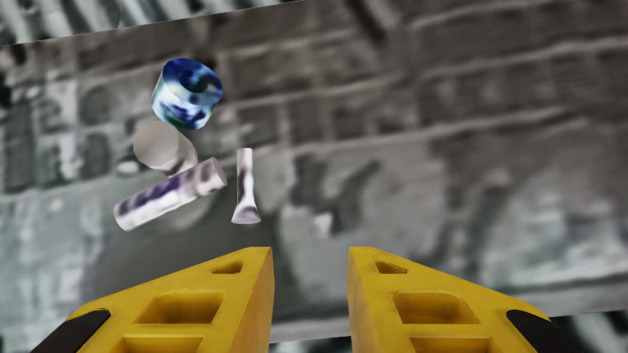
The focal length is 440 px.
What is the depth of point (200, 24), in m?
0.149
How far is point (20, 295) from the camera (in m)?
0.137
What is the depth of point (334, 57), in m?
0.141
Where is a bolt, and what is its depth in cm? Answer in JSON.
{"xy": [244, 163], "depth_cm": 13.1}
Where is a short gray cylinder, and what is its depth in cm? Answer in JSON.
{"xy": [174, 159], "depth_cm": 12.4}
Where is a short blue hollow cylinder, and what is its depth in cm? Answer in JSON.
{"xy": [175, 89], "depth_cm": 12.3}
